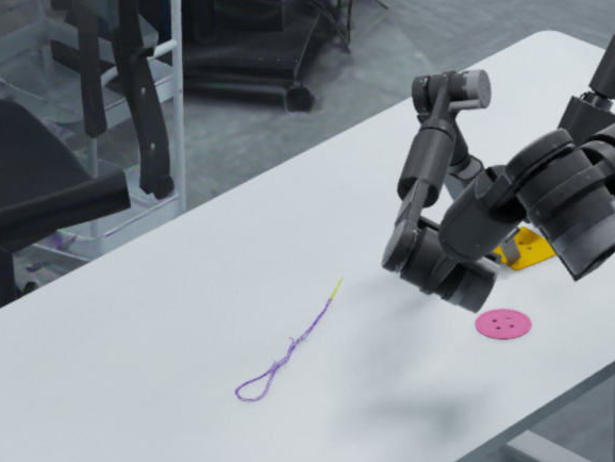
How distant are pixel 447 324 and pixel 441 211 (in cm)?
32.8

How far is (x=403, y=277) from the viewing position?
4008mm

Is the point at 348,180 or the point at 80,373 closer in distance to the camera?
the point at 80,373

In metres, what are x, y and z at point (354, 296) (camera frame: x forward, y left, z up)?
(4.402, -0.069, -0.096)

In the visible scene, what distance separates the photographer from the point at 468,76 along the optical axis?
4.210 meters

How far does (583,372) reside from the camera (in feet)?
13.807

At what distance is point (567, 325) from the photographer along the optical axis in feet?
14.162

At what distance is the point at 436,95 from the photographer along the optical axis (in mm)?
4222

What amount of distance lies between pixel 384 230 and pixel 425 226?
0.518m

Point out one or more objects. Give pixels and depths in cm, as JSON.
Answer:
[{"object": "pink button", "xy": [521, 326], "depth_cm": 431.2}]

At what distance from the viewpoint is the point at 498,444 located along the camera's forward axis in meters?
4.090

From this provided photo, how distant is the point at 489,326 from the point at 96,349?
0.566m

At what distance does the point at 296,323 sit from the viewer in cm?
434.3

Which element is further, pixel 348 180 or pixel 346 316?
pixel 348 180

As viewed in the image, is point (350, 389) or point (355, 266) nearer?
point (350, 389)

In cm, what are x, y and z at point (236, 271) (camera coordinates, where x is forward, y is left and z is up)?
(447.2, 10.5, -6.1)

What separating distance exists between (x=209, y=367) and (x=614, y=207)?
2.671ft

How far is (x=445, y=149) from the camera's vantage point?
4127mm
